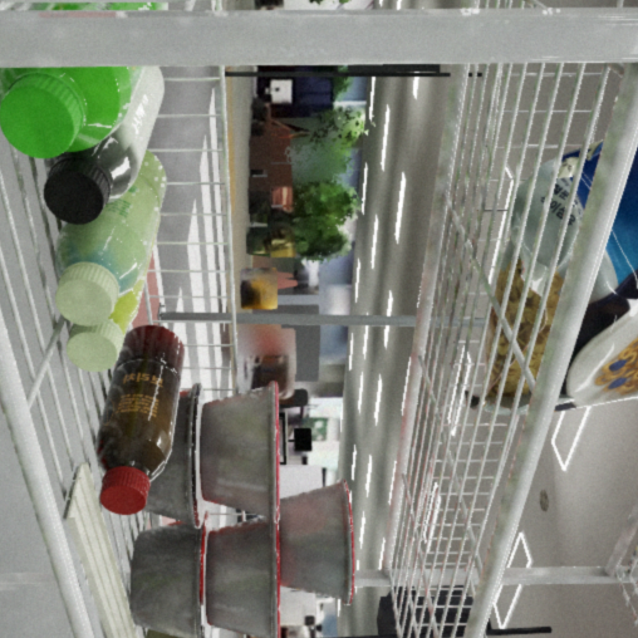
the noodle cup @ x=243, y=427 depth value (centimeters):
57.9
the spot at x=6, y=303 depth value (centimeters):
129.5
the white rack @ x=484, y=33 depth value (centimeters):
25.6
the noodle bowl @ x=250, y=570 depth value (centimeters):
61.0
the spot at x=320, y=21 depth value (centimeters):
25.1
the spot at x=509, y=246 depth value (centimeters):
47.7
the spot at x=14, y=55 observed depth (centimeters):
24.8
